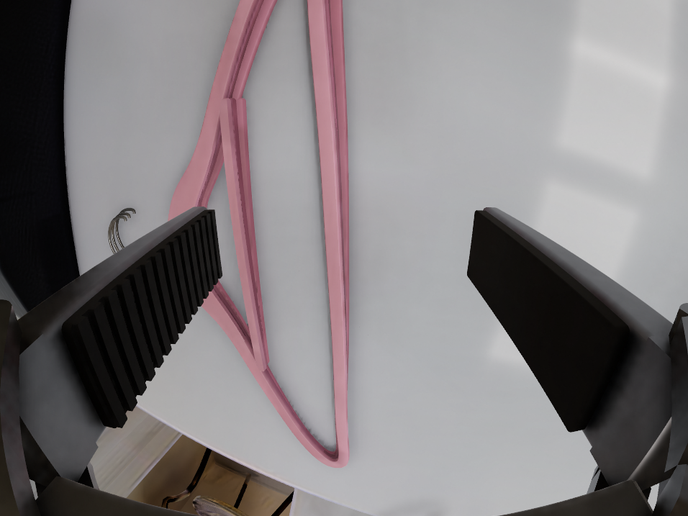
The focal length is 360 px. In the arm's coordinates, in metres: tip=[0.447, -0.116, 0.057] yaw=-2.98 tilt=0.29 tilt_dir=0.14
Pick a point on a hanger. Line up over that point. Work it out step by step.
Hanger: pixel (319, 39)
Going straight down, the gripper lands at: (395, 180)
Offset right in the picture ~ -0.041 m
Offset up in the picture ~ 0.080 m
Picture right, in the arm's axes = (cos(yaw), sin(yaw)) = (cos(-2.98), sin(-2.98)) = (-0.987, -0.161)
Picture up, in the arm's axes = (-sin(yaw), cos(yaw)) = (0.161, -0.987)
Move = offset right * picture right + offset up * picture up = -0.041 * (-0.987, -0.161) + 0.080 * (0.161, -0.987) = (0.053, -0.072) m
Target = tip + move = (0.447, -0.116) + (0.053, -0.072) = (0.500, -0.188) m
Length of the move = sqrt(0.053**2 + (-0.072)**2) = 0.089 m
Already lined up (within 0.02 m)? 0.089 >= 0.02, so no
